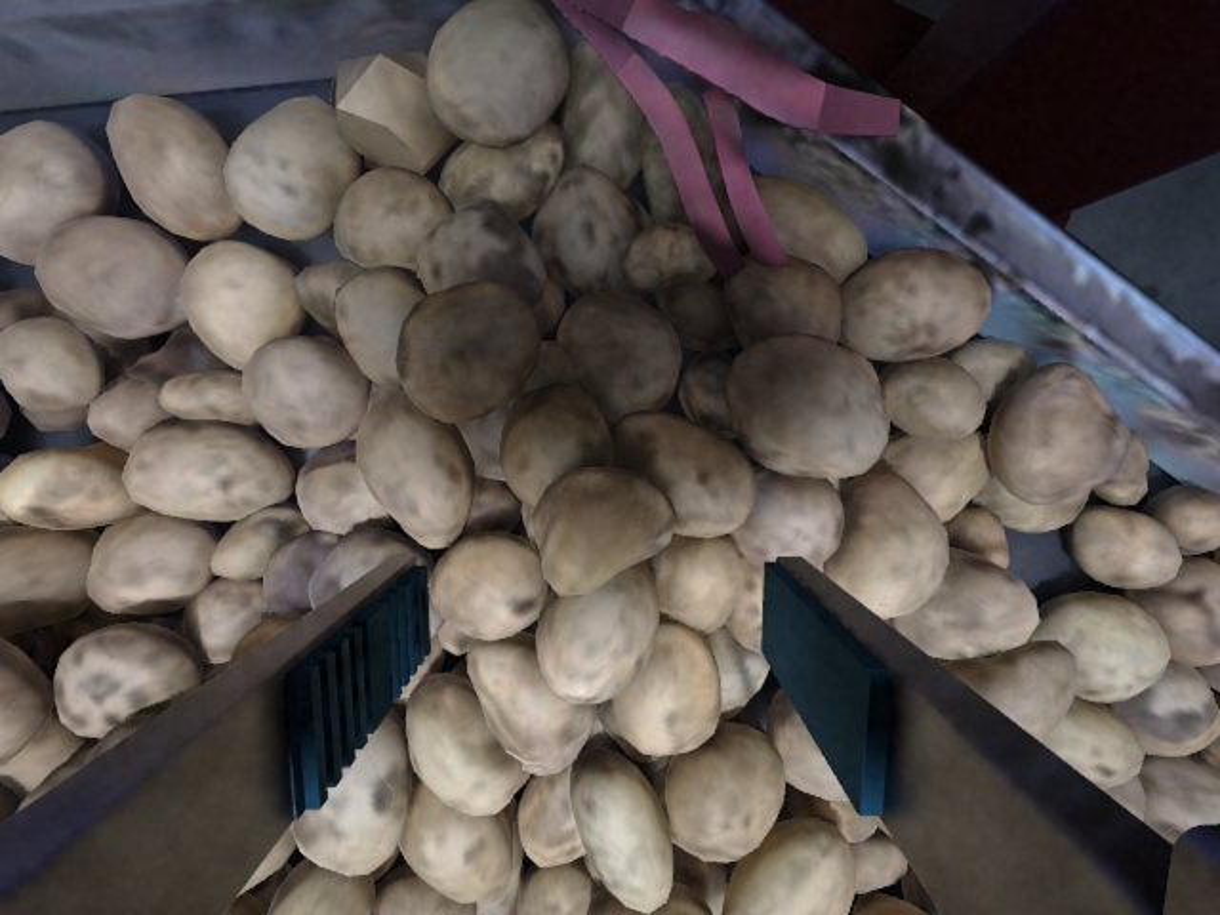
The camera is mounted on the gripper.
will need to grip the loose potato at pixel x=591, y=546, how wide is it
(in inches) 1.7 in.
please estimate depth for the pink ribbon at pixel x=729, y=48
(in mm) 151 mm.
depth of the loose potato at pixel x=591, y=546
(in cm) 14.9 cm.
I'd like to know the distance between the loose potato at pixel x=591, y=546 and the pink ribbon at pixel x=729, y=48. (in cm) 15.2 cm.
